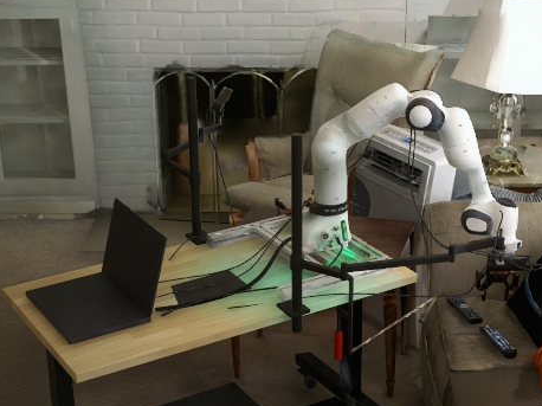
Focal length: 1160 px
**Question:** How far are the table lamp at 524,23 and the black remote at 513,353 from each other (m)?
**Answer:** 1.48

**Question:** what's the real distance pixel 83,332 to the laptop at 108,301
[m]
**Answer:** 0.20

**Question:** Estimate how far pixel 362,206 lies from pixel 104,276 in the physical scene. [m]
**Answer:** 1.41

**Question:** How far does the camera sit from pixel 83,332 (m)?
**Answer:** 3.36

**Question:** Which one is deeper in the image, the black remote at 513,353 or pixel 279,143?
**Answer:** pixel 279,143

**Question:** Need depth of pixel 527,392 from the camera. [m]
**Answer:** 3.51

**Question:** For this image, determine the depth of the laptop at 108,301. [m]
**Answer:** 3.54

